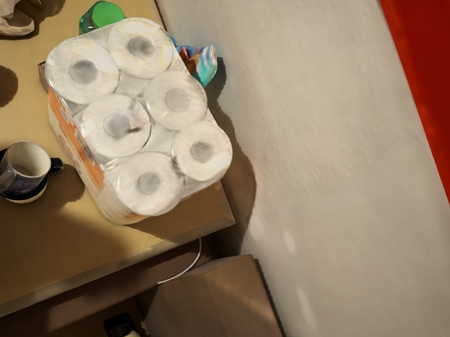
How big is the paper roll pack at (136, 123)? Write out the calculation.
True span: about 31.8 cm
Opposite edges: (84, 33), (181, 201)
Span in pixels = sqrt((181 - 84)^2 + (201 - 33)^2) = 194 px
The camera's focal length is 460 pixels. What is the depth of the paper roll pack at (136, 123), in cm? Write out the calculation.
Depth = focal length * true span / span in pixels = 460 * 31.8 / 194 = 75.4 cm
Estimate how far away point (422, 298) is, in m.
0.648
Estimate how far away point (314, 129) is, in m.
0.738
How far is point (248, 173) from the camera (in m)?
1.019
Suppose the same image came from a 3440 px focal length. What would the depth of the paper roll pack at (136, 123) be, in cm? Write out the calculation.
Depth = focal length * true span / span in pixels = 3440 * 31.8 / 194 = 563.9 cm
